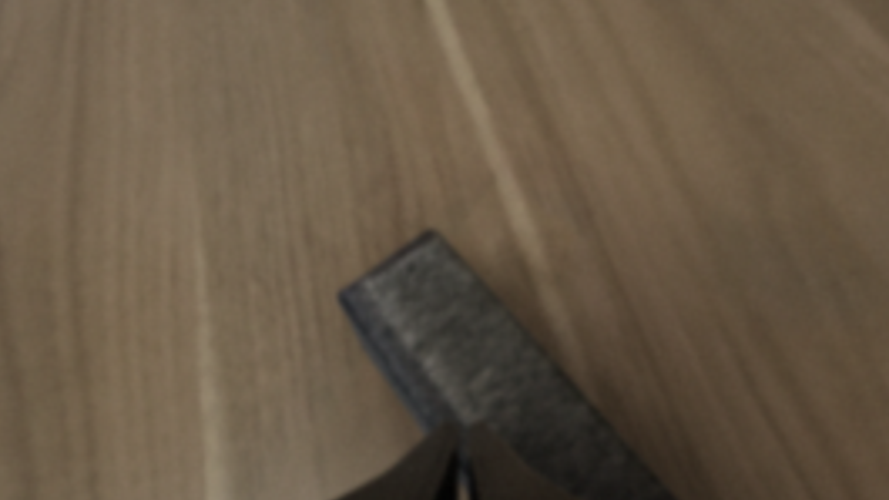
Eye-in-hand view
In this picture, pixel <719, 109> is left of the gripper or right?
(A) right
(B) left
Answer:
(A) right
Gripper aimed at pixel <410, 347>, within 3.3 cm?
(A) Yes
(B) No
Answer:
(A) Yes
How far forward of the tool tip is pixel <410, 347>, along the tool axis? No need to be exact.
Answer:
3 cm.
